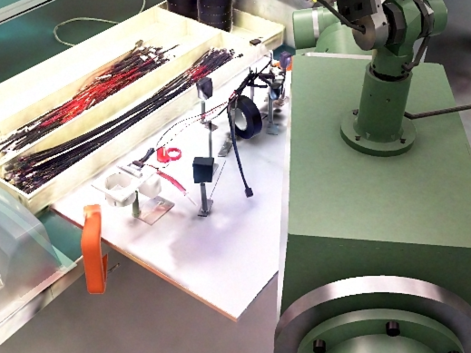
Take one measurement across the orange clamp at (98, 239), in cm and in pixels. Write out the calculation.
Physical size ~ 13.0 cm
Edge pixels: (93, 204), (105, 287)
Apparent size = sqrt((105 - 93)**2 + (287 - 204)**2) = 84 px
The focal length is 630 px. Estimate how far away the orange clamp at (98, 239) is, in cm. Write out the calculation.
Distance = focal length * physical size / apparent size = 630 * 13.0 / 84 = 97.5 cm
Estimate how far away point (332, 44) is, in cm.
82.3
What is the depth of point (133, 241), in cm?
94.9
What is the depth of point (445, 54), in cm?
303.9
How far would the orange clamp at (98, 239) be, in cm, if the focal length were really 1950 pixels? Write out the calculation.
Distance = focal length * physical size / apparent size = 1950 * 13.0 / 84 = 301.8 cm
